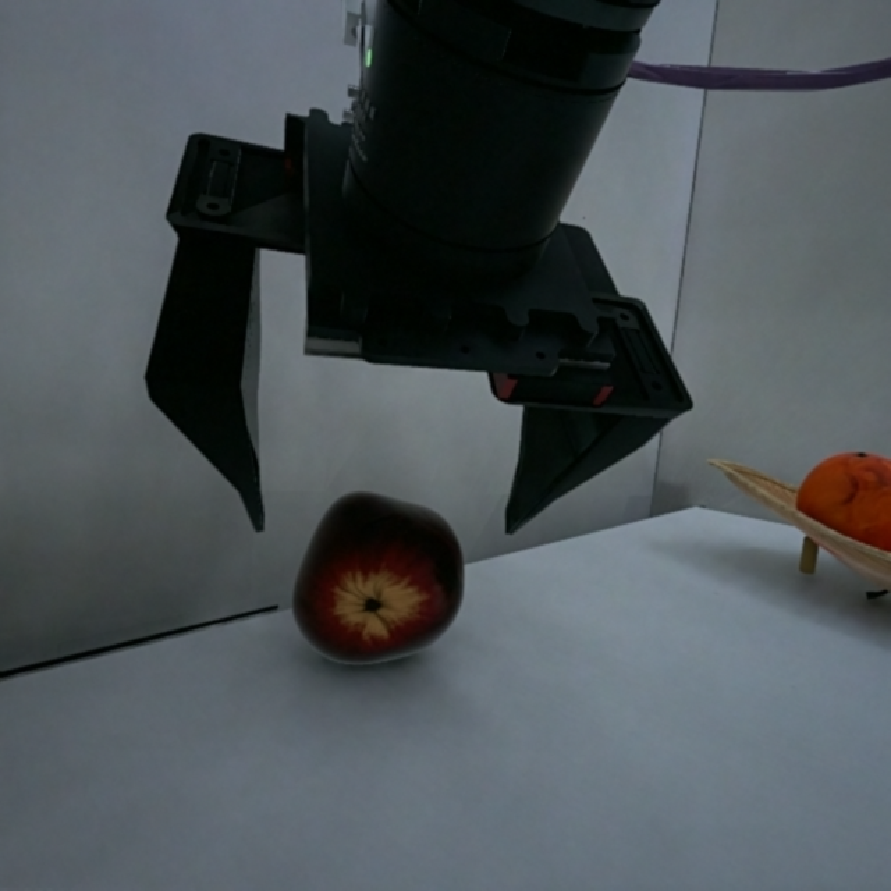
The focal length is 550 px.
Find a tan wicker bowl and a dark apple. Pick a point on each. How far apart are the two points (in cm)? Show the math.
Tan wicker bowl: at (880, 564), depth ≈ 30.2 cm
Dark apple: at (365, 596), depth ≈ 19.5 cm
Gap in the image plane ≈ 26.8 cm
Depth gap = 30.2 - 19.5 = 10.7 cm
Total distance = sqrt(gap in the image plane^2 + depth gap^2) = sqrt(26.8^2 + 10.7^2) = 28.9 cm
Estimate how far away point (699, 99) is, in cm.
64.8
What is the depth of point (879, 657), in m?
0.27
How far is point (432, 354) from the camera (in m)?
0.13
